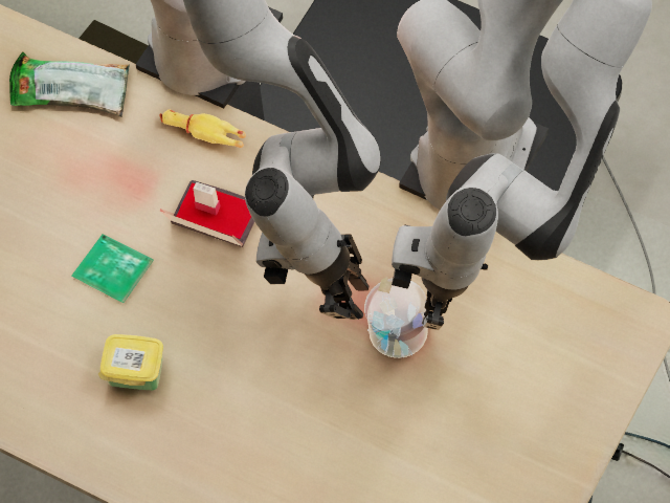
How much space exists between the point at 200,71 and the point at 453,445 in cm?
76.5

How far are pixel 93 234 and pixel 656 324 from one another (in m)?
0.916

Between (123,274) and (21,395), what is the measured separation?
25.6 centimetres

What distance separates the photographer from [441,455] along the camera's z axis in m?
3.519

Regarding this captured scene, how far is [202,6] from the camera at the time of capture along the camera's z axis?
3.175 meters

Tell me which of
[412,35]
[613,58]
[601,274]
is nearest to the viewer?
[613,58]

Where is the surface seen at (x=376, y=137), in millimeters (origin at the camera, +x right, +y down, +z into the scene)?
(78, -215, 4354)

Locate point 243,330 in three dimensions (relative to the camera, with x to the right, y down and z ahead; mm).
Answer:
(-145, 125, 3632)

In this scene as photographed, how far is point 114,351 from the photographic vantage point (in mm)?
3567

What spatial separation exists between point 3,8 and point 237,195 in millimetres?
558

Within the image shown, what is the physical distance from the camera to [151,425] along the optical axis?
356.2 cm

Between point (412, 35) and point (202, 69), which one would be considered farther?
point (202, 69)

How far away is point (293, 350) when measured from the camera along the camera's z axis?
3612 millimetres

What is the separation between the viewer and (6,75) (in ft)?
12.704

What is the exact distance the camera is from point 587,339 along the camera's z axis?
359.9 cm

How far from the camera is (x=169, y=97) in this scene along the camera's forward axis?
12.592ft

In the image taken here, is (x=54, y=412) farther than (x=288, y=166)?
Yes
